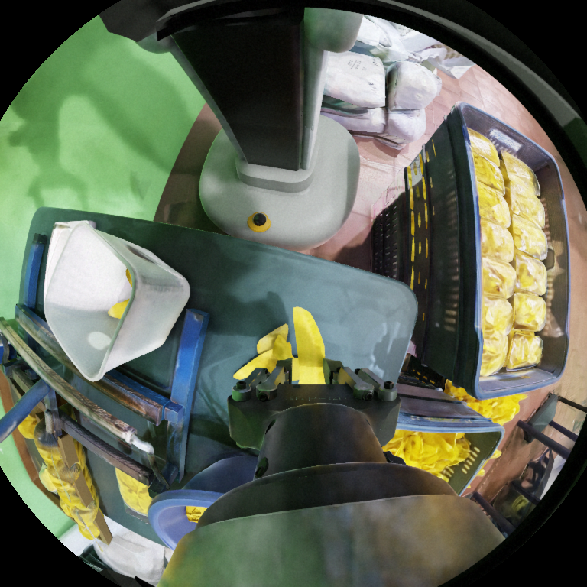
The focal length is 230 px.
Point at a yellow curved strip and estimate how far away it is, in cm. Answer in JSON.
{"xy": [315, 346], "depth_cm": 22.3}
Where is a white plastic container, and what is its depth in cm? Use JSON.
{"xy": [157, 285], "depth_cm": 20.2}
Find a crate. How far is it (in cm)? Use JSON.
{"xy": [395, 236], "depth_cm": 70.1}
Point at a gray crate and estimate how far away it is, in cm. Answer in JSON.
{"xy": [418, 416], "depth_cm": 38.5}
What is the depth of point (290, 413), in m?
0.083
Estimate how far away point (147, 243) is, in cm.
29.4
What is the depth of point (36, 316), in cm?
25.2
